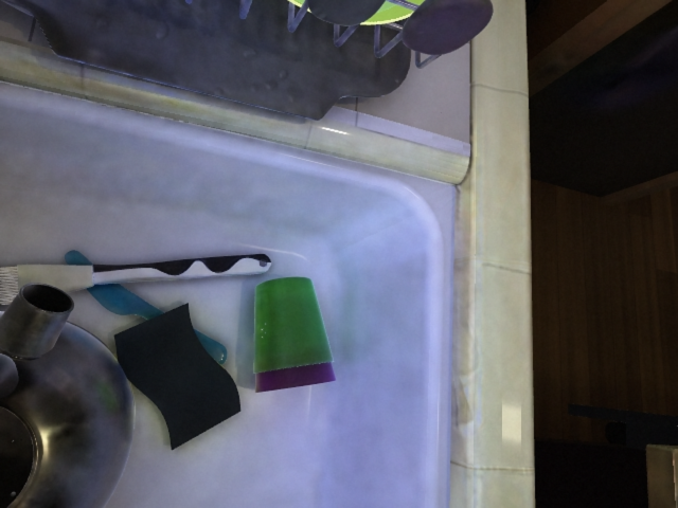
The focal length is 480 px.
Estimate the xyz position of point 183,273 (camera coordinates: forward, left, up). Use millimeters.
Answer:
(461, 148, -19)

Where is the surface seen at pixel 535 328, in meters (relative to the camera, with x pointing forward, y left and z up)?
(1.587, -0.647, -0.246)

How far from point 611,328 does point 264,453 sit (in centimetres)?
163.1

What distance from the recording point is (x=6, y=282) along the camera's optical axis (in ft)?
1.317

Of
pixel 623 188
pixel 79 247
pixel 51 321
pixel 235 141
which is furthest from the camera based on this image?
pixel 623 188

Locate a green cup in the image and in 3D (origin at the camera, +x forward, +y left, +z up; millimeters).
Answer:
(278, 333), at (434, 55, -72)

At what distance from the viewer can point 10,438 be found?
15.43 inches

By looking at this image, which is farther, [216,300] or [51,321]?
[216,300]

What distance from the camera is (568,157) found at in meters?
1.526

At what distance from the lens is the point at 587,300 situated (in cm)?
170.1

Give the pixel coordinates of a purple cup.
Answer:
[316,376]

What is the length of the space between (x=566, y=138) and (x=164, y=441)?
1373mm

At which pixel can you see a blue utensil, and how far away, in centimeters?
[117,292], 44.1 centimeters

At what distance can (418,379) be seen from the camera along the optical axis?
396mm

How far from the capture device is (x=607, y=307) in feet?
5.685

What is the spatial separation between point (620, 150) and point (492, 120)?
1.279 m

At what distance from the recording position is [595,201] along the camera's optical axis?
1.809 meters

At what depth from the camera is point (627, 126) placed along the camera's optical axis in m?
1.329

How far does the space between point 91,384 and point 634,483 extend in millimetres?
1499

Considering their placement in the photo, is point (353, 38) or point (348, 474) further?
point (348, 474)
